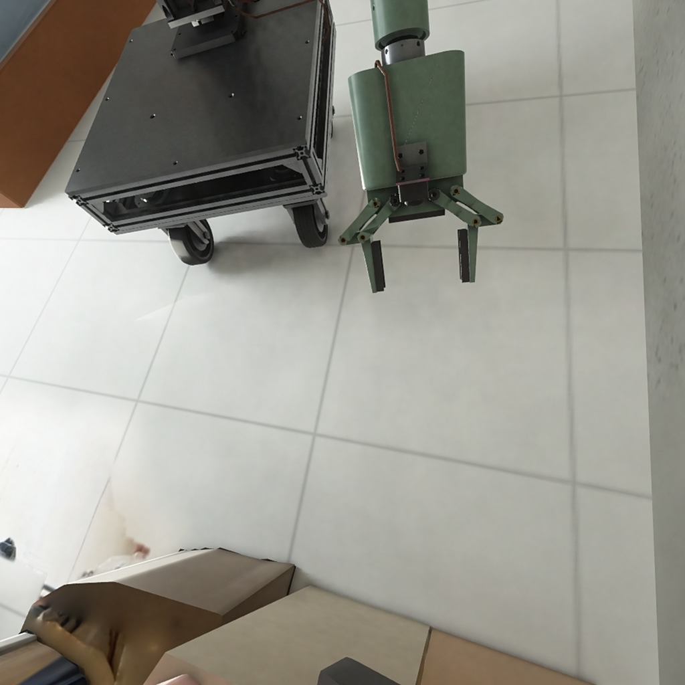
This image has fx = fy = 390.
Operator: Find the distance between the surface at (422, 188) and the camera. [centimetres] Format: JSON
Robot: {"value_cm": 32.2}
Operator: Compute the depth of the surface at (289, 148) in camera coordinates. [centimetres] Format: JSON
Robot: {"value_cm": 69.2}
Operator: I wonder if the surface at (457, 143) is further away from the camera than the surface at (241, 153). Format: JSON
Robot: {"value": false}
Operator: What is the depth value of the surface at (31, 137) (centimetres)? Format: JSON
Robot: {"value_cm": 149.4}
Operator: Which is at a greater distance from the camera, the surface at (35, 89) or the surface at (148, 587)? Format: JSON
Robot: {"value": "surface at (35, 89)"}
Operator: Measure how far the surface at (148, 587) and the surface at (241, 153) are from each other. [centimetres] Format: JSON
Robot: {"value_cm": 70.9}
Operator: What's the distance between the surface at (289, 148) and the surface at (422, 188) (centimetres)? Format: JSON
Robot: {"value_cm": 45.8}
